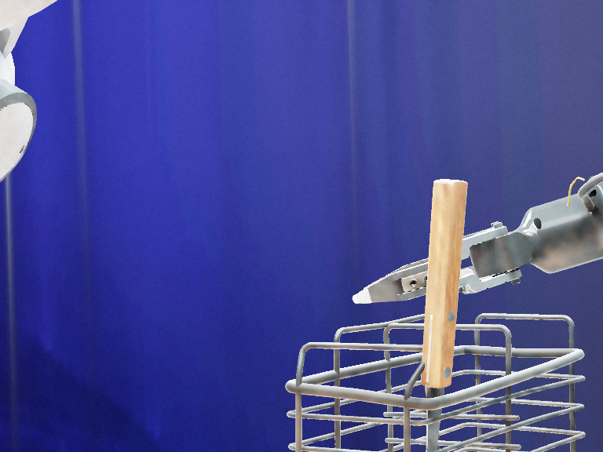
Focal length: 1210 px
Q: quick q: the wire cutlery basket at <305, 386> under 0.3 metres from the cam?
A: Nope.
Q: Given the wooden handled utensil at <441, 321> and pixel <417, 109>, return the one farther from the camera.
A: pixel <417, 109>
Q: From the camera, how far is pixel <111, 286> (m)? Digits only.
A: 1.91
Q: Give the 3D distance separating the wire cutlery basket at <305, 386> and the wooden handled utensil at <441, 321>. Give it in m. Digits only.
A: 0.08
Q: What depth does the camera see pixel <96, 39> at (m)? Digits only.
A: 1.91
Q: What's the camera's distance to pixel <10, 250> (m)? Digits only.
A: 2.00
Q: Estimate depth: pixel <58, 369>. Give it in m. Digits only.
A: 1.96
